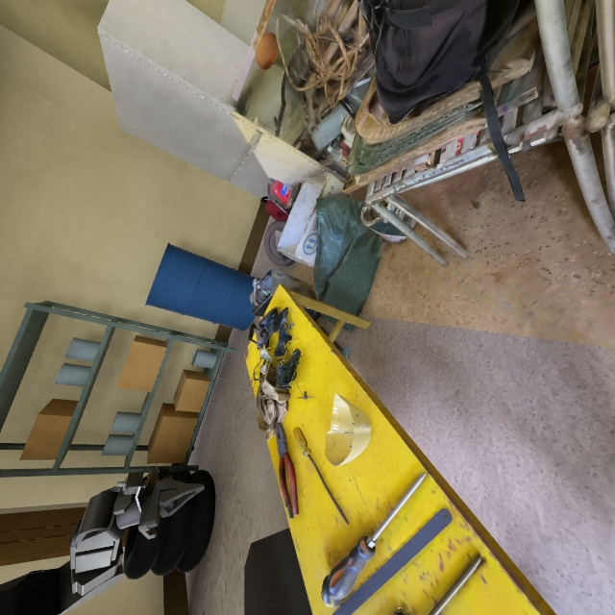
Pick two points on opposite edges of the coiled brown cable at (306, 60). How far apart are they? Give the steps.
Actual span ≈ 33.7 cm
Opposite edges: (294, 88), (328, 17)
Span in pixels = √((328 − 294)² + (88 − 17)²) = 79 px
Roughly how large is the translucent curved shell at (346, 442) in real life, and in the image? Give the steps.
Actual span ≈ 9.5 cm
Opposite edges: (341, 464), (355, 404)
Span in pixels = √((355 − 341)² + (464 − 404)²) = 62 px
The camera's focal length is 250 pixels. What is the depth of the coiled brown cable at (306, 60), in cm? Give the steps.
Depth = focal length × actual span / span in pixels = 250 × 33.7 / 79 = 106.6 cm
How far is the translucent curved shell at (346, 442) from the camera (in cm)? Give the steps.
Depth = focal length × actual span / span in pixels = 250 × 9.5 / 62 = 38.3 cm
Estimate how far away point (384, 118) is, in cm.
54.5
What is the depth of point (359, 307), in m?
1.222
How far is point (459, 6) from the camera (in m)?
0.327
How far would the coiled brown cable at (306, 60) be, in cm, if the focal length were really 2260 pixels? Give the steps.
Depth = focal length × actual span / span in pixels = 2260 × 33.7 / 79 = 964.1 cm
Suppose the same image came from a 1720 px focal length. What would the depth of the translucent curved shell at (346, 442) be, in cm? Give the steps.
Depth = focal length × actual span / span in pixels = 1720 × 9.5 / 62 = 263.5 cm
